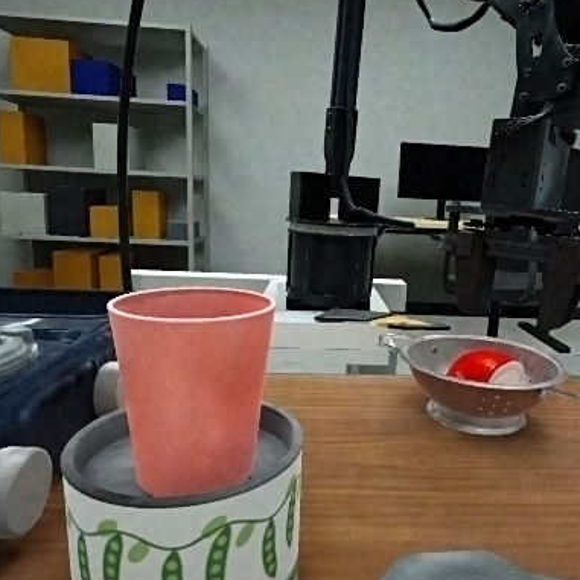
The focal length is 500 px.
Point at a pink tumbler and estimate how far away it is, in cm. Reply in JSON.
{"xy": [204, 427], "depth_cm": 12.6}
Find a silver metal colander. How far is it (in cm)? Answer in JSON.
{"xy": [445, 404], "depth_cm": 28.0}
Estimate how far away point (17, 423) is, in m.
0.186
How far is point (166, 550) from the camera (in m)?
0.119
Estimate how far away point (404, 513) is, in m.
0.206
